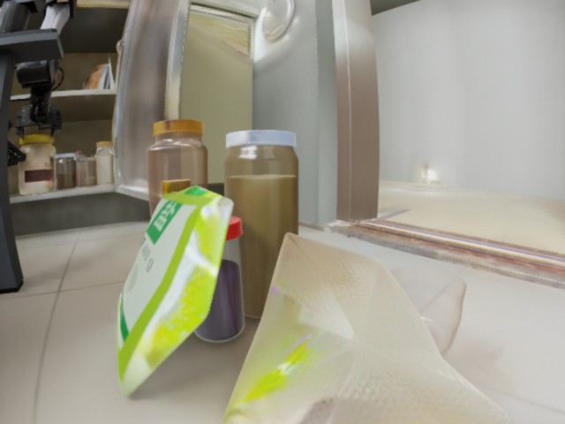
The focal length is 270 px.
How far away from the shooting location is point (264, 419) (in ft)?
0.386

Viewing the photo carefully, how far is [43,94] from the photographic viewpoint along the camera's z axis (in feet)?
1.280

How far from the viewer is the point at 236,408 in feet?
0.430

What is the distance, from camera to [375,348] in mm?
132

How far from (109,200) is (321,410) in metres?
0.838

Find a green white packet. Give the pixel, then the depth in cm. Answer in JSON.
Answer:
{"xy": [194, 228], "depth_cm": 16.0}

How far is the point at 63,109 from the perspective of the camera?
68.6 centimetres

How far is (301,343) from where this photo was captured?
0.484 ft

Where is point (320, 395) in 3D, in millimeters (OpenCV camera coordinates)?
(19, 95, 116)

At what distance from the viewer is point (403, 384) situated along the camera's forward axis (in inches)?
4.37

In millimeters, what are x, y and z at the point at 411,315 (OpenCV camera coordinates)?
(88, 70, 159)

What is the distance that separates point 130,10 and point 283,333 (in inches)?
35.65

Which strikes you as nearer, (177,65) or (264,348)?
(264,348)

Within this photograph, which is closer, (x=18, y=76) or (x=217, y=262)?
(x=217, y=262)

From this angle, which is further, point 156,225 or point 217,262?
point 156,225

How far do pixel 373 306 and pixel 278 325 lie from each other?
0.208ft

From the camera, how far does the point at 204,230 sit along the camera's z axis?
0.154 meters

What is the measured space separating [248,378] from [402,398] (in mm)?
92
